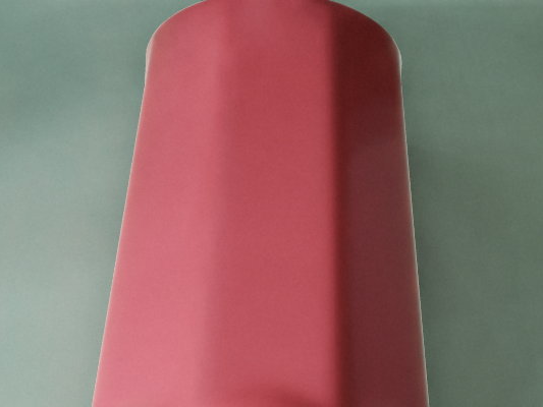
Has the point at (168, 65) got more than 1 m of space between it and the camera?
no

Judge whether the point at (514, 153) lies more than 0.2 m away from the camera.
yes

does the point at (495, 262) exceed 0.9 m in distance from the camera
no

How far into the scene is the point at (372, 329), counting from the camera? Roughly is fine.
0.47 m

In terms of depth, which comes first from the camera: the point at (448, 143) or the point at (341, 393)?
the point at (341, 393)

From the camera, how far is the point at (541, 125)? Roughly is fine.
0.57 m

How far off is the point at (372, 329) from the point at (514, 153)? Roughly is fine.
0.12 m

